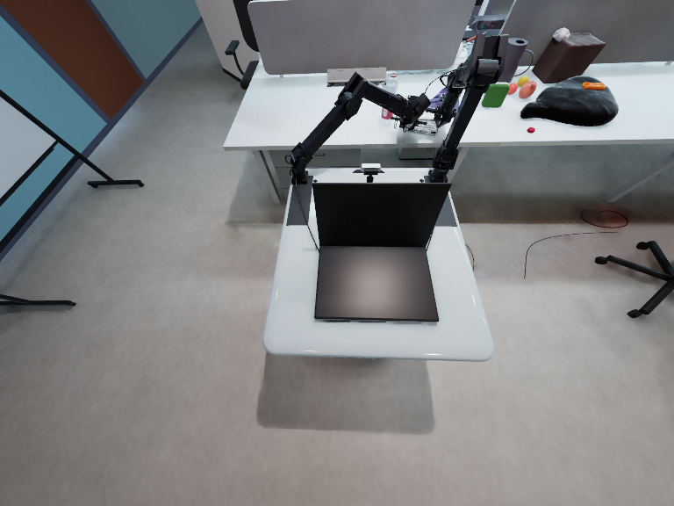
Depth of the dark brown box at (584,48) from the viewer? 1126 millimeters
Is the surface at (265,412) nearer to the point the photo was taken from than the laptop at (368,245)? Reply YES or NO. NO
Let me know the depth of the surface at (304,175). 926 millimeters
Quick one: depth of the surface at (193,254)? 1684 millimeters
Which is the closer of the two, the surface at (222,162) or the surface at (512,297)? the surface at (512,297)
